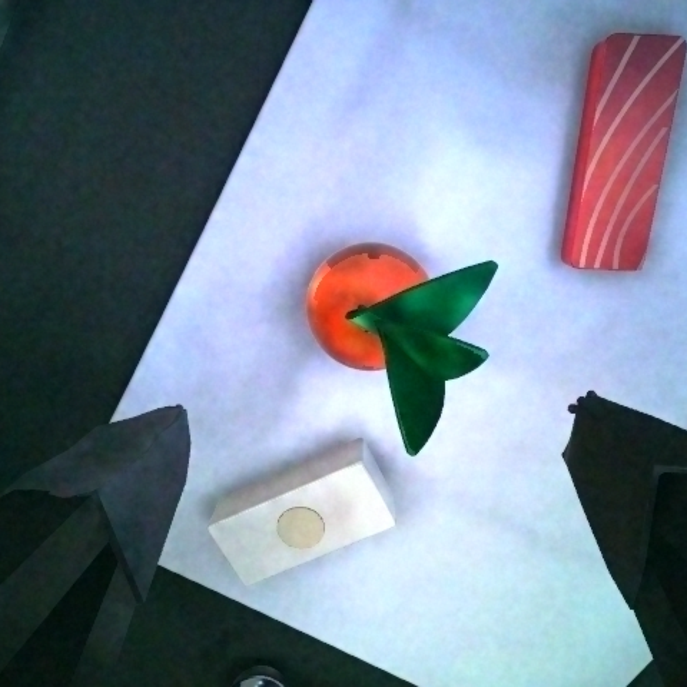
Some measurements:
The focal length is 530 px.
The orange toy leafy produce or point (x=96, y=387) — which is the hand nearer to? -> The orange toy leafy produce.
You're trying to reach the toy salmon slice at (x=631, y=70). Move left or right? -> Right.
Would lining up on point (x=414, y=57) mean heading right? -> Yes.
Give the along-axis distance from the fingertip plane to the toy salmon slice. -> About 0.117 metres.
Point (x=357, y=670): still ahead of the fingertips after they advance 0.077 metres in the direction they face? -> No.
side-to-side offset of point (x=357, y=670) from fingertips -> Left by 0.002 metres.
